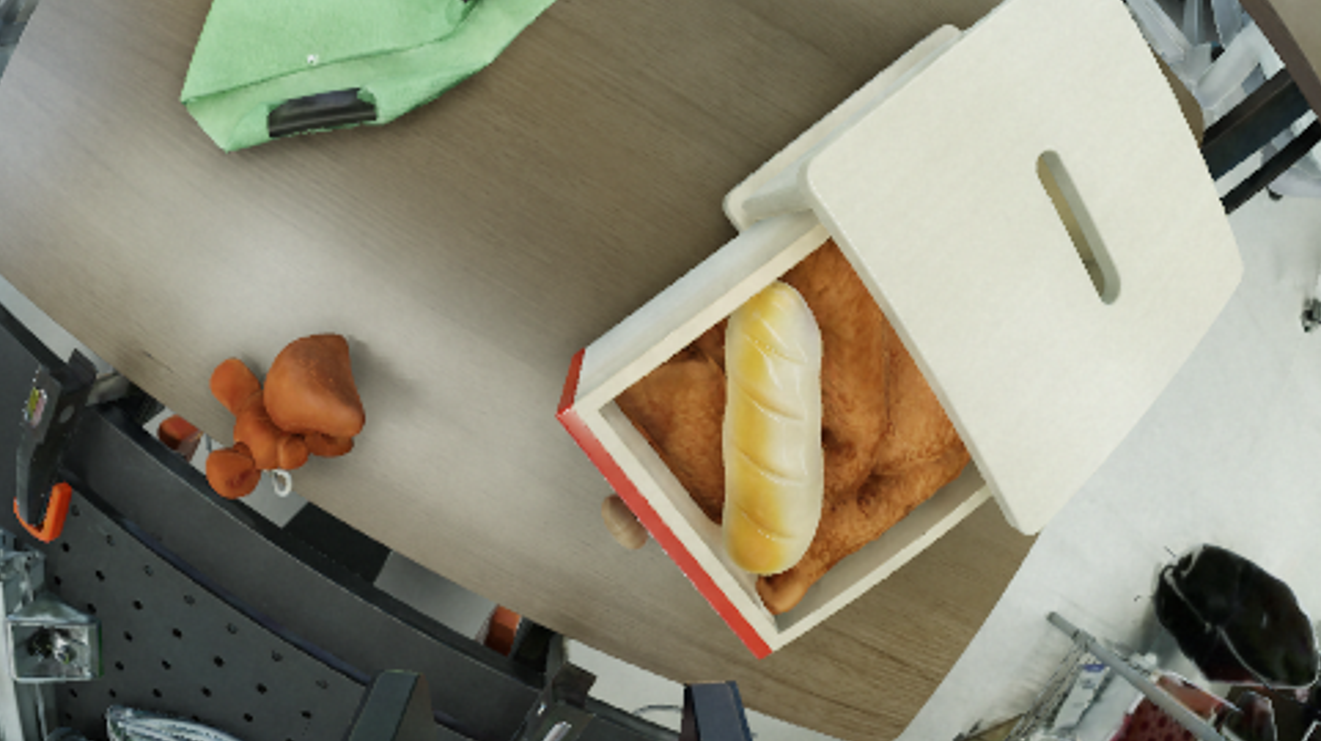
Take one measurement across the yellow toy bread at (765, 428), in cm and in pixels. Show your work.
True size ≈ 3.1 cm
Endpoints: (722, 428), (820, 428)
Apparent size = 820 - 722 = 98 px
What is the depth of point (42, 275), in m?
0.262
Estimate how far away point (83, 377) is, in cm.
23.8
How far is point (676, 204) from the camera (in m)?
0.278
